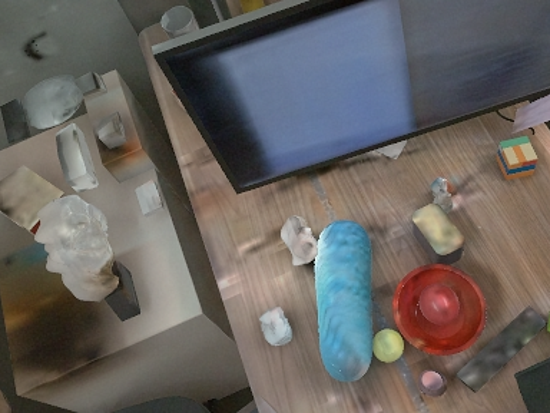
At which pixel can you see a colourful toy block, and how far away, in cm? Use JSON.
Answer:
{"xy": [512, 158], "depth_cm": 117.4}

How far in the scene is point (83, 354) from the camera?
1363mm

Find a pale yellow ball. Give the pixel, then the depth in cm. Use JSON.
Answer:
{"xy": [388, 350], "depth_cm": 107.4}

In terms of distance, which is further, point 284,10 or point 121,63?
point 121,63

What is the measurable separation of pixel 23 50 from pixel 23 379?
78.4 centimetres

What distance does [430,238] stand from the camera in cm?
111.8

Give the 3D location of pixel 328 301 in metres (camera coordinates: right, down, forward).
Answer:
(0.094, 0.167, 1.093)

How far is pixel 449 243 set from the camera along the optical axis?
43.58 inches

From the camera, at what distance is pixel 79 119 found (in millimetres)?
1653

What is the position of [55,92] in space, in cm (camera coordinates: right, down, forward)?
(-46.7, -24.2, 134.4)

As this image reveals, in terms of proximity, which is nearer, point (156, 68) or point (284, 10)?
point (284, 10)

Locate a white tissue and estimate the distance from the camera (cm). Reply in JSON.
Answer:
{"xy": [271, 324], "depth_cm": 112.2}

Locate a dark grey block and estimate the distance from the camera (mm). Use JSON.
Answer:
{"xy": [506, 349], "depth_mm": 1068}

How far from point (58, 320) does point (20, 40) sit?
679 millimetres

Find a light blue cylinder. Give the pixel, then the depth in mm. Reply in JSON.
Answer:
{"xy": [353, 288], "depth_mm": 1098}

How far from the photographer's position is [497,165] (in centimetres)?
123.6

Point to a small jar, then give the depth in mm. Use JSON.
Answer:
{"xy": [434, 389], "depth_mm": 1039}

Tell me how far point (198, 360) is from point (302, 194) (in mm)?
573

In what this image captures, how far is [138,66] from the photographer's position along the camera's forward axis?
1722 mm

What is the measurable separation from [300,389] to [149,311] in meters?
0.417

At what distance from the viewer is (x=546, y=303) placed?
1103 millimetres

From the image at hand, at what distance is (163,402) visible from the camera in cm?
152.6

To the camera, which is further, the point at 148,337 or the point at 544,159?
the point at 148,337
